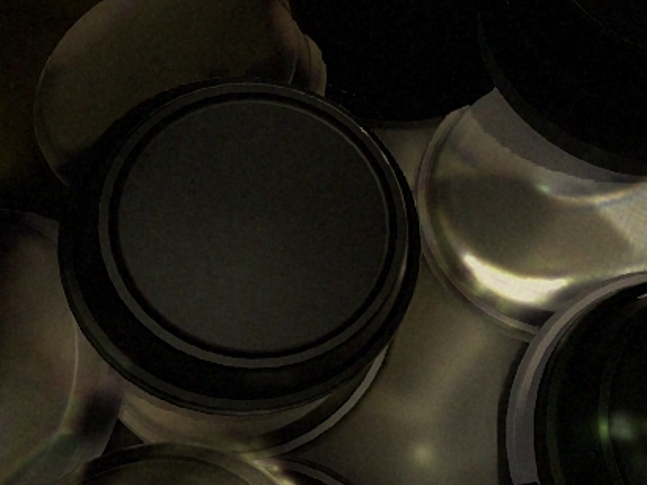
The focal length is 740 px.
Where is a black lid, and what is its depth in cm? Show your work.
Location: (241, 222)
Endpoints: (58, 247), (422, 247)
Span in the image = 422 - 58 = 364 px
Physical span: about 9.1 cm
Distance = focal length * physical span / span in the image = 740 * 9.1 / 364 = 18.5 cm
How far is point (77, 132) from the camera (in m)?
0.213
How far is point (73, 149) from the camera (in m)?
0.210
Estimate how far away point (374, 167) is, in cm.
19.6
